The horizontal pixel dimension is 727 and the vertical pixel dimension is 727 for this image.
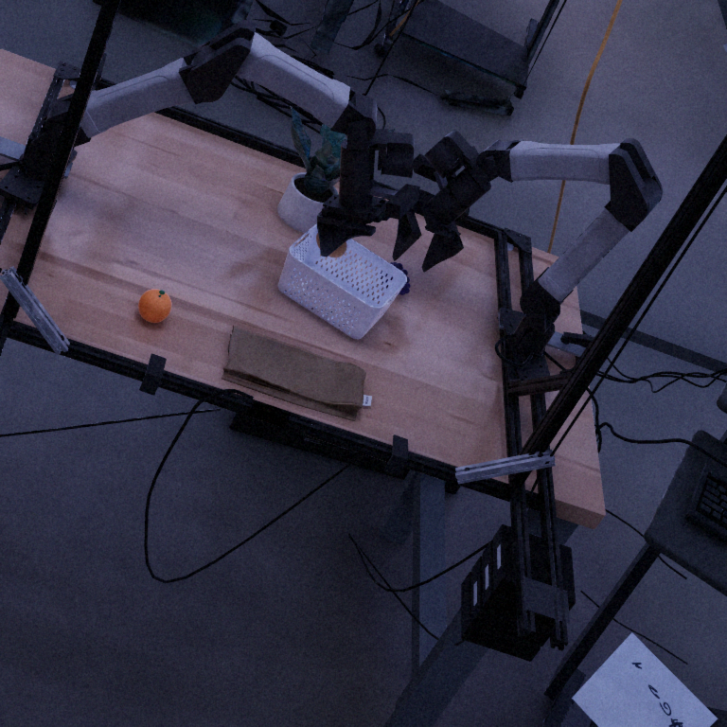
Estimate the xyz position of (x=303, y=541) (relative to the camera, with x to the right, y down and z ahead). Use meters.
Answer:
(-0.137, 0.408, 3.301)

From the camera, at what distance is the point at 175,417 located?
11.276ft

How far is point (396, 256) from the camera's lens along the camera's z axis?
2589mm

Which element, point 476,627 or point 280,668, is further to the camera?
point 280,668

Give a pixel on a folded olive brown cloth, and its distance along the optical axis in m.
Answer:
[329,383], 2.364 m

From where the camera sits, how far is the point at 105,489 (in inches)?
125.16

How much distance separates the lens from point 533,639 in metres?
2.287

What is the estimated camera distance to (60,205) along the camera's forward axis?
8.035 ft

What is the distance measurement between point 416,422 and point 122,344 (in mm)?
503

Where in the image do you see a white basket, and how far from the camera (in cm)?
(294,261), 245.6 cm

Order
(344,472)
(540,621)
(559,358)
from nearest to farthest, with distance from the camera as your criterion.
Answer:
(540,621)
(559,358)
(344,472)

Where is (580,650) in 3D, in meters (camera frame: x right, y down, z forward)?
(0.449, 0.594, 2.990)

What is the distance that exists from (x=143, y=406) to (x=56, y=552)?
527 millimetres

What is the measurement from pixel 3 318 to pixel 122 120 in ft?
1.346

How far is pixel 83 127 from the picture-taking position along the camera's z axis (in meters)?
2.356

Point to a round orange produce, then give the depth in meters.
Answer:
[158, 302], 2.289 meters

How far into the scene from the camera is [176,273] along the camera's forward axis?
2.439 metres

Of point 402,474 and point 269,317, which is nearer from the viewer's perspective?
point 269,317

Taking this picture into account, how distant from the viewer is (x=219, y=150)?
277.5 cm

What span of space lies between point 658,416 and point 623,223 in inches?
76.61
